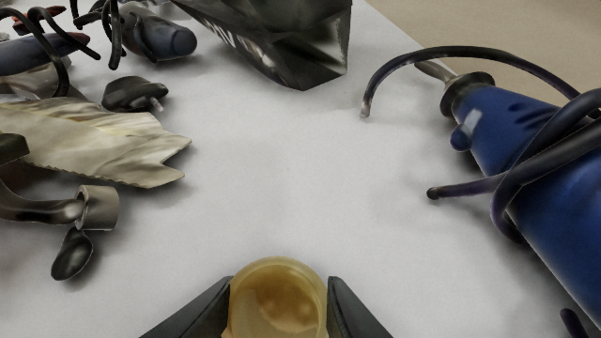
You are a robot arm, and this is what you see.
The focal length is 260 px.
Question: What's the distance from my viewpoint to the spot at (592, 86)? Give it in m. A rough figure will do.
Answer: It's about 0.21 metres away.

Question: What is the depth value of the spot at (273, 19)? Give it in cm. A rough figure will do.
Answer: That's 14 centimetres.

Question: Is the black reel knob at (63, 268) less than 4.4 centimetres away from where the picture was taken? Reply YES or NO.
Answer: NO

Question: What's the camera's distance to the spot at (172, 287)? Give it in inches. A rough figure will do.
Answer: I'd say 4 inches.

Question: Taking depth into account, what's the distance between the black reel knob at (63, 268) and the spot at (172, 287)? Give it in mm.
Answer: They're about 36 millimetres apart.

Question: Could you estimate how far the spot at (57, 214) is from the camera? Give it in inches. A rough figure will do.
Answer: It's roughly 4 inches from the lens.

